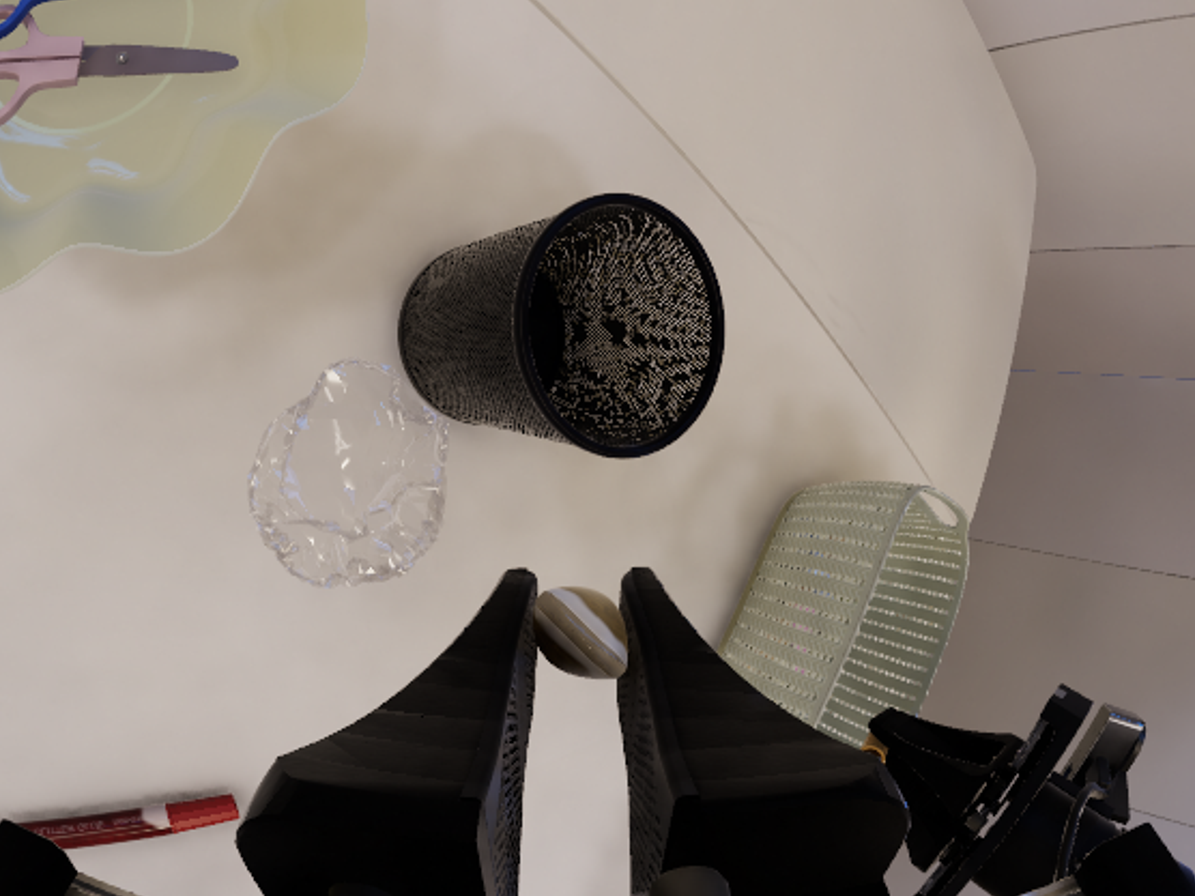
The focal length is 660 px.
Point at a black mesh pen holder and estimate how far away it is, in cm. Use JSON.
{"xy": [469, 359], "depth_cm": 21.2}
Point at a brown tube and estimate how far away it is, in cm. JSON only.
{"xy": [598, 647], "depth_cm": 8.4}
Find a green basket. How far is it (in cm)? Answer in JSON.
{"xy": [830, 626], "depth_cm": 32.4}
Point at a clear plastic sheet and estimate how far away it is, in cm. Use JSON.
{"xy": [355, 439], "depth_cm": 23.7}
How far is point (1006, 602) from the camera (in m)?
0.997
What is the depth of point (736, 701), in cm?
7.0
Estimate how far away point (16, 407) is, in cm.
18.4
